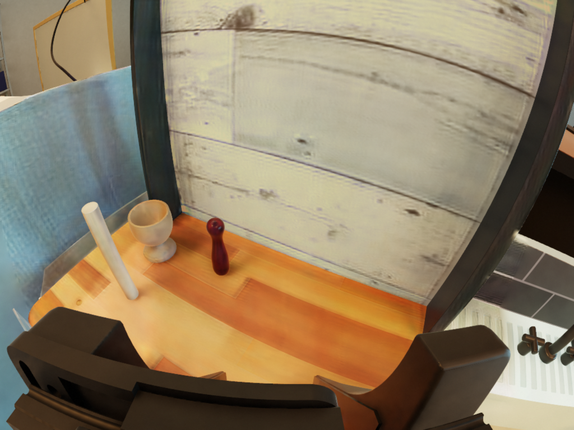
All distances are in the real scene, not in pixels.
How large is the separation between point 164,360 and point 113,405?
0.693ft

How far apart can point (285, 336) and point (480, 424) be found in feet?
0.734

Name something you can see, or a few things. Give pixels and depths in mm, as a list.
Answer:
- pale wooden stick (93, 224): 182 mm
- dark red wooden pin (217, 233): 246 mm
- pale wooden egg cup (156, 239): 265 mm

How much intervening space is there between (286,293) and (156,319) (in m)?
0.134

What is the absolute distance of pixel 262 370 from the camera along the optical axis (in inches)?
8.27

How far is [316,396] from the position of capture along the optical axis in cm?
3.2

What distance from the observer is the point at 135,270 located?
27.9 cm

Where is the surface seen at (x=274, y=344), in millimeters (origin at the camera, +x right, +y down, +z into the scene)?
(-11, 115, 231)

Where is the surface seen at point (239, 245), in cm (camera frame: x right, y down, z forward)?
(-5.6, 3.6, 32.3)

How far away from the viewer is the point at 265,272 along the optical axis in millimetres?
295

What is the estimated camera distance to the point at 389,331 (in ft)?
0.801

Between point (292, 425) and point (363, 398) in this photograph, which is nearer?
point (292, 425)

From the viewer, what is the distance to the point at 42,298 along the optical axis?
0.224 m

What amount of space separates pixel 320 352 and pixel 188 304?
13.4cm

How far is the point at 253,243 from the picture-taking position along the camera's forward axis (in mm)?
327

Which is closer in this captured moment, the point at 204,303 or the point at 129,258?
the point at 204,303

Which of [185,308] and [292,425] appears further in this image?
[185,308]

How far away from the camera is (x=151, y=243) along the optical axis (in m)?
0.267
